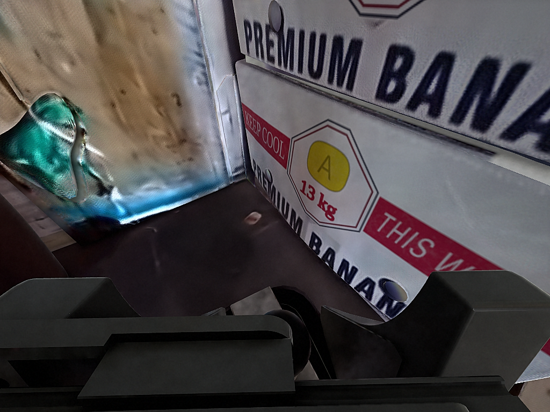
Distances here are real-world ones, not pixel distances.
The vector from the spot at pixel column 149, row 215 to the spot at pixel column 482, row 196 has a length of 0.512m.
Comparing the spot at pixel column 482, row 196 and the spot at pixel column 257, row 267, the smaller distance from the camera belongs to the spot at pixel column 482, row 196.
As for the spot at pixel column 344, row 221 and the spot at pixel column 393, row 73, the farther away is the spot at pixel column 344, row 221.
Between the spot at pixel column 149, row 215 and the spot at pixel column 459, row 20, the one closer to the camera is the spot at pixel column 459, row 20.
